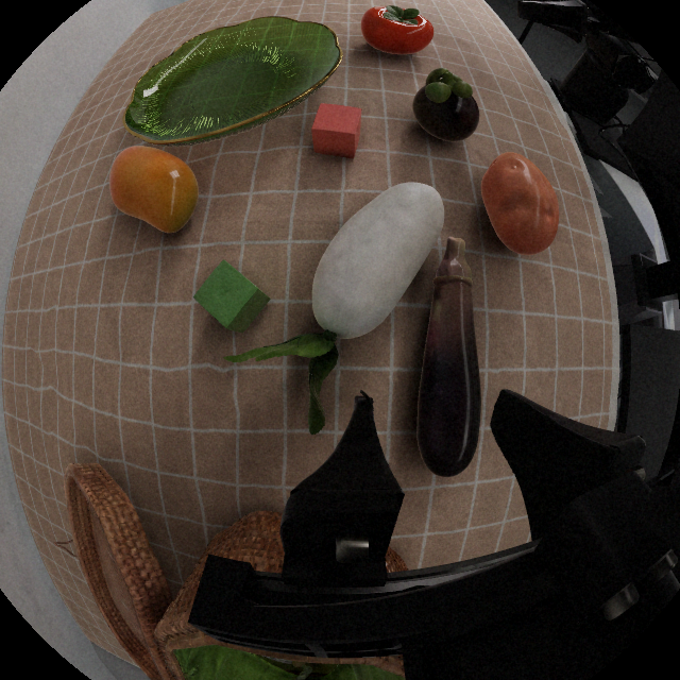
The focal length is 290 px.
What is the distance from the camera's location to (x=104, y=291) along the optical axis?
21.1cm

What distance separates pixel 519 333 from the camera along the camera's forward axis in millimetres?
211

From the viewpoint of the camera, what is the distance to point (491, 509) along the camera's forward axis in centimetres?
20.1

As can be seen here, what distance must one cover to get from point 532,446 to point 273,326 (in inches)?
7.08

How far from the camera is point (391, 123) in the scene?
0.729 ft

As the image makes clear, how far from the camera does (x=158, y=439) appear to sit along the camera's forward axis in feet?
0.67

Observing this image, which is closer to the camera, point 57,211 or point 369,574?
point 369,574

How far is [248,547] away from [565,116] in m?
0.61

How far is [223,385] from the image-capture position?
0.21 meters

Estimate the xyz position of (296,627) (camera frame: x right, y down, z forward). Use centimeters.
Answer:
(-0.7, 4.9, 3.2)

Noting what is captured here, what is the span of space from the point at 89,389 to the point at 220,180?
9.20 inches

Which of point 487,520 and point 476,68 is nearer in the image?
point 487,520

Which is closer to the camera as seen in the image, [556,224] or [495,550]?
[556,224]

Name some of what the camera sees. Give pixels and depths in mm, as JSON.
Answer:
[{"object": "mango", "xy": [141, 170], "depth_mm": 162}, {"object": "persimmon", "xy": [417, 31], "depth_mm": 181}, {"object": "purple eggplant", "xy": [455, 452], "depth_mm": 164}, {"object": "green plate", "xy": [273, 58], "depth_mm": 224}, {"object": "green block", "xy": [227, 303], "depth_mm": 176}, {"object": "potato", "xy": [528, 202], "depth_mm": 156}]

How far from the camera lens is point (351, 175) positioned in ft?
0.71

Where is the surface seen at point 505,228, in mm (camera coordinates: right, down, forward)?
(119, -80, 176)

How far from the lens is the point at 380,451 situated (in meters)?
0.07

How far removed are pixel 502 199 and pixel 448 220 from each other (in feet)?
0.17
